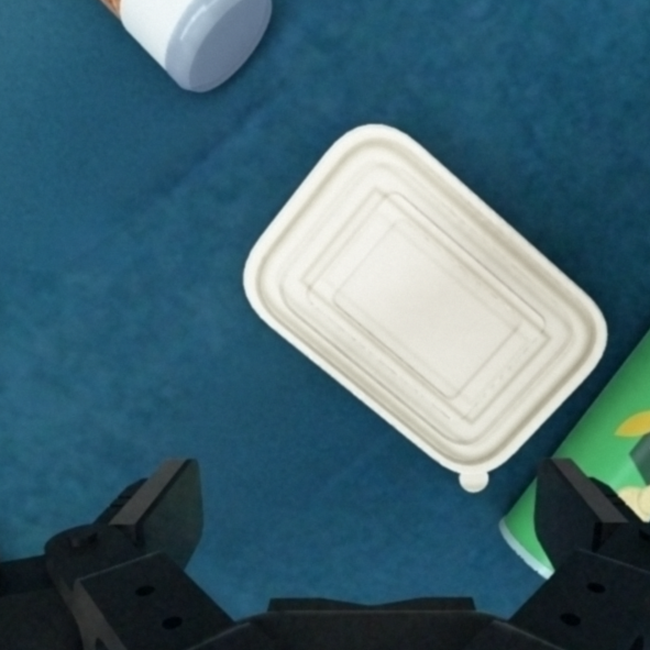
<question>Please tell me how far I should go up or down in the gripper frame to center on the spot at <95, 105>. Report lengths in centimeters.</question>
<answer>up: 13.5</answer>
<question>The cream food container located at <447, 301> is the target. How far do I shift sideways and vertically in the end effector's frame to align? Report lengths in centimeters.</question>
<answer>right: 4.4, up: 2.8</answer>
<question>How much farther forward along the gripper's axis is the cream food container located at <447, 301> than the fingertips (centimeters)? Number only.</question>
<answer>18.1</answer>
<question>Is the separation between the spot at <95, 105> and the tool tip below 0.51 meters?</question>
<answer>yes</answer>
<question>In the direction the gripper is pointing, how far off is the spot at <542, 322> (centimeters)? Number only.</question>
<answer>17.8</answer>
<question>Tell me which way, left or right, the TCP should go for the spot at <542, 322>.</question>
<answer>right</answer>
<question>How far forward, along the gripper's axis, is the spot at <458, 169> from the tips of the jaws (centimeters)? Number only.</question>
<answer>22.3</answer>
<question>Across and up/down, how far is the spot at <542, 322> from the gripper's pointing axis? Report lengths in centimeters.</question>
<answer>right: 9.7, up: 1.6</answer>
